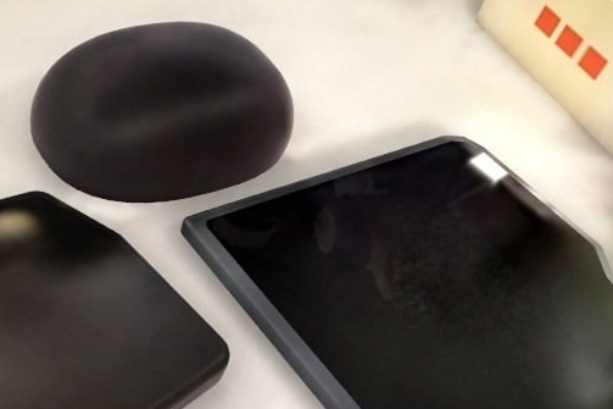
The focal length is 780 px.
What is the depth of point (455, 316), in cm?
29.6
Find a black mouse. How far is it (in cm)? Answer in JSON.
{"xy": [177, 138], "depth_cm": 29.3}
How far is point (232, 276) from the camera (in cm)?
28.2
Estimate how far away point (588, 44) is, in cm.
42.0
